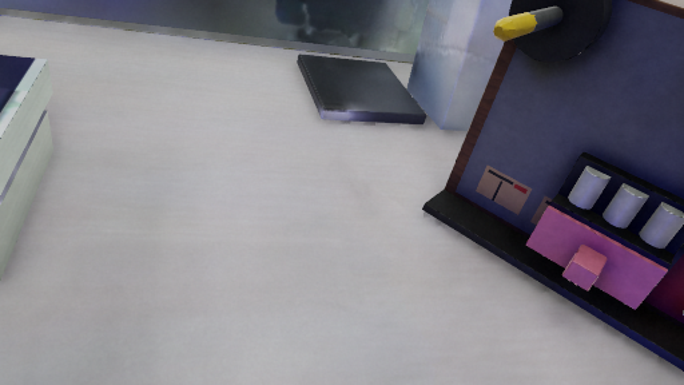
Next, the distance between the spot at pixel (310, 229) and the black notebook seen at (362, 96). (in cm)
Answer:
Around 17.4 centimeters, point to point.
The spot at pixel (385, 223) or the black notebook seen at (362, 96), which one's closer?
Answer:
The spot at pixel (385, 223) is the nearer one.
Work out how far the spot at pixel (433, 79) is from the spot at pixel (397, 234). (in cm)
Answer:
The distance is about 19.0 centimeters.
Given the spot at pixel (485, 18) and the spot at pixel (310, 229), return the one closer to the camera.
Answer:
That's the spot at pixel (310, 229).
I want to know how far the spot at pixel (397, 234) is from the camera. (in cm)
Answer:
Roughly 28.5 centimeters from the viewpoint.
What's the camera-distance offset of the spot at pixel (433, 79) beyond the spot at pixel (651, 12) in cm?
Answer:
Just about 20.1 centimeters.
